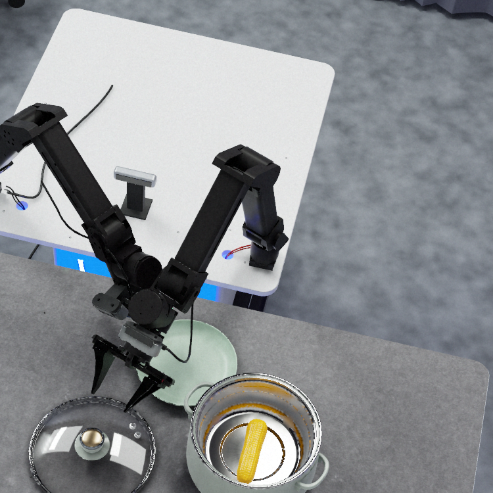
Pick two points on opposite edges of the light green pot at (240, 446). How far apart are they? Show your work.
Physical span ≈ 24.9 cm
Edge pixels: (186, 457), (322, 431)
Span in pixels = √((322 − 186)² + (457 − 431)²) = 138 px
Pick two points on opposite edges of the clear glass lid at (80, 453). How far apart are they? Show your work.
Physical span ≈ 23.7 cm
Edge pixels: (28, 453), (156, 453)
Span in pixels = 156 − 28 = 128 px
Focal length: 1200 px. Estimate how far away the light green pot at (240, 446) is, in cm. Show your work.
Depth = focal length × physical span ÷ span in pixels = 1200 × 24.9 ÷ 138 = 216.5 cm
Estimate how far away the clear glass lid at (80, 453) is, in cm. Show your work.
Depth = focal length × physical span ÷ span in pixels = 1200 × 23.7 ÷ 128 = 222.2 cm
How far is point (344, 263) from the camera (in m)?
3.535
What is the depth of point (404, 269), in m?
3.542
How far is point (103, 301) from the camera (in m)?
2.280
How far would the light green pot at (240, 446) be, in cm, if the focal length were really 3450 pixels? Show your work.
Depth = focal length × physical span ÷ span in pixels = 3450 × 24.9 ÷ 138 = 622.5 cm
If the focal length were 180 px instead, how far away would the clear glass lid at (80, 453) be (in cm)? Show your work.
Depth = focal length × physical span ÷ span in pixels = 180 × 23.7 ÷ 128 = 33.3 cm
